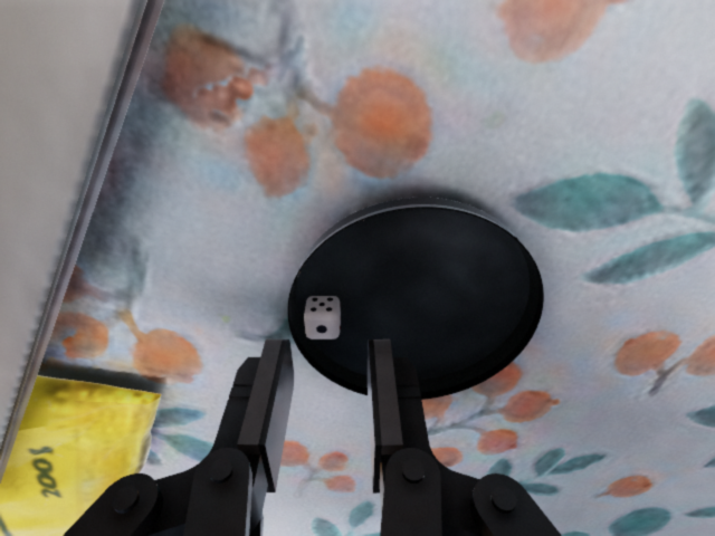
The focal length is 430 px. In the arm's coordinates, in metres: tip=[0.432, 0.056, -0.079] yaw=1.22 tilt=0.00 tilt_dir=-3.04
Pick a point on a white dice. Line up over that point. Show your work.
White dice: at (322, 317)
Where the gripper would land: (331, 337)
Offset right in the picture ≈ -0.003 m
Offset up in the picture ≈ 0.009 m
Picture right, in the arm's axes = (cos(yaw), sin(yaw)) = (cos(1.22), sin(1.22)) = (0.344, 0.939)
Picture up, in the arm's axes = (-sin(yaw), cos(yaw)) = (-0.939, 0.344)
Move = offset right * picture right + offset up * picture up = -0.003 * (0.344, 0.939) + 0.009 * (-0.939, 0.344) = (-0.009, 0.000) m
Target = tip + move = (0.432, 0.056) + (-0.009, 0.000) = (0.423, 0.056) m
Distance to move = sqrt((-0.009)^2 + 0.000^2) = 0.009 m
Already lined up (within 0.02 m)? 0.009 < 0.02, so yes
